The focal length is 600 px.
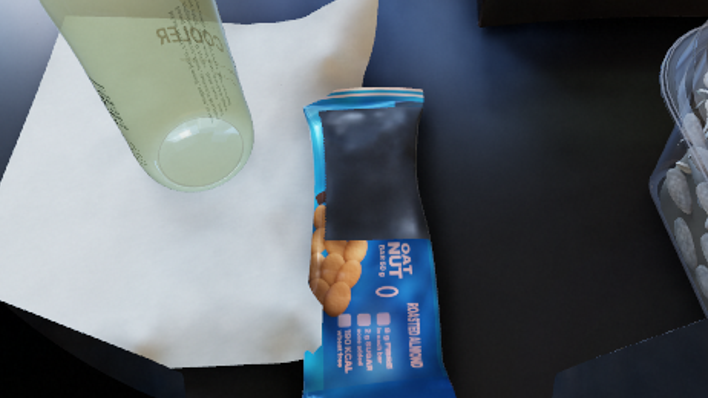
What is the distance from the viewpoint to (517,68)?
26.8 cm

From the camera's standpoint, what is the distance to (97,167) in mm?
247

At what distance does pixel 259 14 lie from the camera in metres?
0.291

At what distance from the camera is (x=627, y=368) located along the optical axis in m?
0.081

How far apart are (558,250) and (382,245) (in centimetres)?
6.7

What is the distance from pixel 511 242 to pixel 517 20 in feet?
0.366

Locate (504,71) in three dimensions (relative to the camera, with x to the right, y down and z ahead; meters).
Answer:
(0.068, -0.057, 0.268)

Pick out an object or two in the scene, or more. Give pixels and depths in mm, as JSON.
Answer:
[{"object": "snack wrapper", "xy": [360, 311], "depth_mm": 199}]

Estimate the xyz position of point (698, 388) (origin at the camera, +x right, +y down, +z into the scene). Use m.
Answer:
(0.038, 0.021, 0.066)

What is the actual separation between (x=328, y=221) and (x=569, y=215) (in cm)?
9.3

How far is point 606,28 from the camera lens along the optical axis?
10.97 inches

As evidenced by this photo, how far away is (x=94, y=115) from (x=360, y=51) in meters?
0.119

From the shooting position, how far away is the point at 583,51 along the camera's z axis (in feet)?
0.892

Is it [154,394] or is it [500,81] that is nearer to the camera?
[154,394]

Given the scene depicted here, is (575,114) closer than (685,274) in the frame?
No

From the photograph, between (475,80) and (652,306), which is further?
(475,80)

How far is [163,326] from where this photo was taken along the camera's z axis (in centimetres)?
20.4

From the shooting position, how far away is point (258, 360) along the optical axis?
0.196m
